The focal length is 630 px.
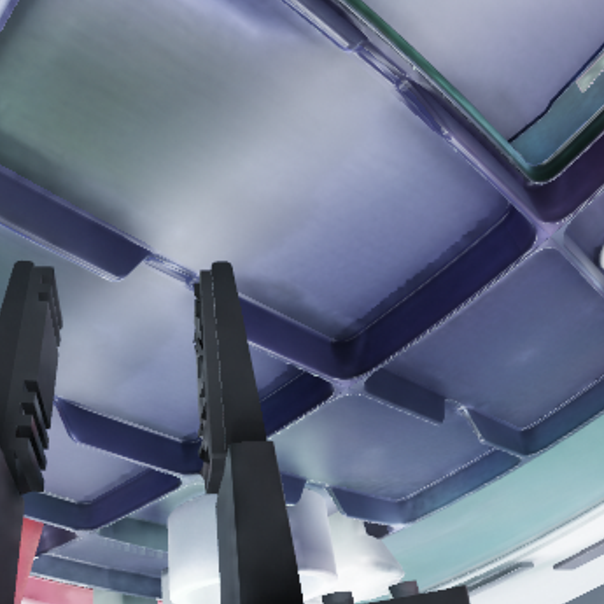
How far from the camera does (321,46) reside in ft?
0.507

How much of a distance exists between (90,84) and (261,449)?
4.36 inches

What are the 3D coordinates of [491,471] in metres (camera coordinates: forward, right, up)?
(0.370, 0.118, -0.106)

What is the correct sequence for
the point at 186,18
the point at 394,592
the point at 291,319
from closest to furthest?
the point at 394,592
the point at 186,18
the point at 291,319

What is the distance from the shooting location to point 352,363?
0.247m

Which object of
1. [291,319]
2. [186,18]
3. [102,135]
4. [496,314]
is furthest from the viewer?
[496,314]

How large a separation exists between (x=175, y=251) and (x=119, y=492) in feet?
0.596

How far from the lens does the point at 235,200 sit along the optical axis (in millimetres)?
188

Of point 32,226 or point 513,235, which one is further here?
point 513,235

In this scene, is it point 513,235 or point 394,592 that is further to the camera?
point 513,235

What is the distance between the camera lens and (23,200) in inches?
6.46

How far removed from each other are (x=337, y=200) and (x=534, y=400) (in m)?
0.204

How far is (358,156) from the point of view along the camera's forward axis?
0.185m

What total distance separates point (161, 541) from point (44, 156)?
28.0 cm

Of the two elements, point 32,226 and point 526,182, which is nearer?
point 32,226

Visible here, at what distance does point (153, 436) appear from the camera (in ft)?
0.925

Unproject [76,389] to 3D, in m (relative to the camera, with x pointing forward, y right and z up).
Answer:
(0.249, -0.091, -0.039)

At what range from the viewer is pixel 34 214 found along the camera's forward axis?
165mm

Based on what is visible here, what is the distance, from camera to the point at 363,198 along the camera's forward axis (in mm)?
198

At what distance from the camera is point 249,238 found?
7.92 inches

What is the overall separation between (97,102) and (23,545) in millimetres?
265

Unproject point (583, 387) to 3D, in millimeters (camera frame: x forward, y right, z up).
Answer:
(343, 164, -55)

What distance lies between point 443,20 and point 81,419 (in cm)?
20.8
